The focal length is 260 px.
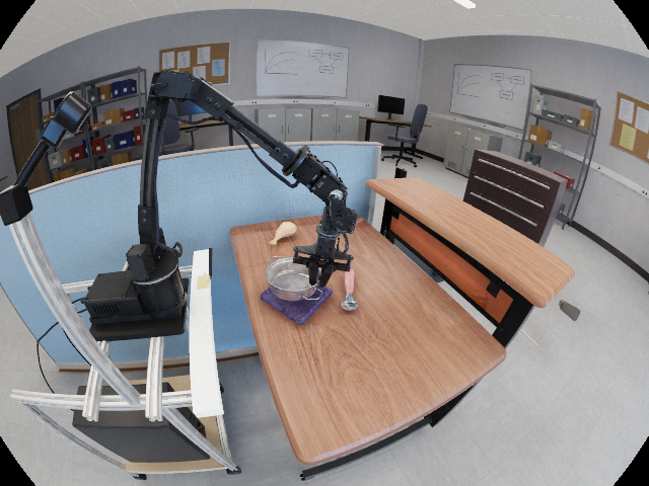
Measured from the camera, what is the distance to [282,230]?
65.5 cm

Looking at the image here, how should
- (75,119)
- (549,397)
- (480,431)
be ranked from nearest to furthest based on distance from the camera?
(75,119)
(480,431)
(549,397)

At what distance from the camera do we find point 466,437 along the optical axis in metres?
0.68

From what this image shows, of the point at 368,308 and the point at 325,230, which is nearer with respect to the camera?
the point at 325,230

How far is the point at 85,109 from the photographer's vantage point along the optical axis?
117mm

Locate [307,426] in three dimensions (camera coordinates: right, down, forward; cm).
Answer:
(-2.1, 23.3, 27.1)

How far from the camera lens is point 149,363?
1.008 feet

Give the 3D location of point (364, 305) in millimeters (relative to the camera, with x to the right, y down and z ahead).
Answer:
(75, 117, 474)

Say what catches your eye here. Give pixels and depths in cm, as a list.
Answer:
- red handled spoon (352, 305): 46.8 cm
- silver pot (284, 279): 47.9 cm

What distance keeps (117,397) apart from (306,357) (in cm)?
31.6

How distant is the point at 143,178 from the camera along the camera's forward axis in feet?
0.98

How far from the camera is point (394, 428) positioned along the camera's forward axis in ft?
0.89

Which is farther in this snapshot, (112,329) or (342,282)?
(342,282)

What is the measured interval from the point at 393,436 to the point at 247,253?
72.4 centimetres

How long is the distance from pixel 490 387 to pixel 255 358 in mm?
1047

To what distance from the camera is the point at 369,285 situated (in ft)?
1.72

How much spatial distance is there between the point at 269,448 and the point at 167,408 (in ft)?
1.96

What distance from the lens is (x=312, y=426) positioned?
0.27 metres
